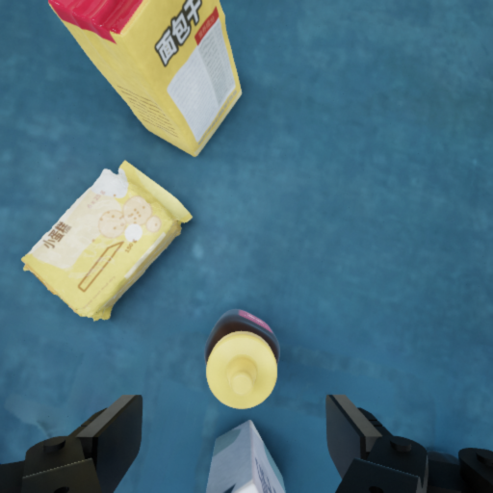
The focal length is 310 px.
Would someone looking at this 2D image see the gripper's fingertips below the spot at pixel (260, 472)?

No.

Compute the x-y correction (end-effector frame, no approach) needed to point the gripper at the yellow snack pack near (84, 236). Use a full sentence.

The horizontal and vertical correction to target the yellow snack pack near (84, 236) is 0.145 metres to the left and 0.097 metres up.

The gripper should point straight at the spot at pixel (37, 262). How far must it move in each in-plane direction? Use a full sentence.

Lining the jaws up with the spot at pixel (37, 262) requires a translation of 0.186 metres to the left and 0.073 metres up.

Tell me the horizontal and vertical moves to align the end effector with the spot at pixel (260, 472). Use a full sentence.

Lining the jaws up with the spot at pixel (260, 472) requires a translation of 0.016 metres to the right and 0.089 metres down.

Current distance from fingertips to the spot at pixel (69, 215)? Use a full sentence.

From the end effector fingertips to the spot at pixel (69, 215) it is 0.250 metres.

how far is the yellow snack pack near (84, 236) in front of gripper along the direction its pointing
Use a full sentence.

The remaining forward travel before the fingers are even with the yellow snack pack near (84, 236) is 0.151 metres.

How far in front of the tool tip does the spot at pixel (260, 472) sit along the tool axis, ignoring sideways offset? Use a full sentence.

In the gripper's forward direction, the gap from the tips to the spot at pixel (260, 472) measures 0.123 metres.

